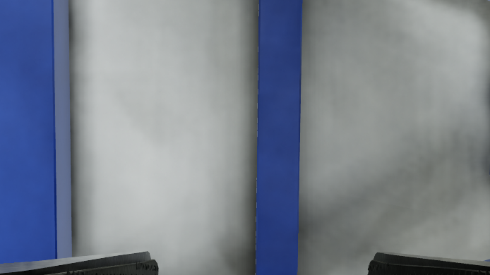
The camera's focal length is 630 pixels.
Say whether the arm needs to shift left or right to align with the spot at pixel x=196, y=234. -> left
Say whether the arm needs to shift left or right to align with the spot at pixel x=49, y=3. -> left
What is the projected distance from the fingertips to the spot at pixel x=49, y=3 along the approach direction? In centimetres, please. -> 3.7
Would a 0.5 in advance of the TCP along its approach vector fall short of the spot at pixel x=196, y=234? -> yes
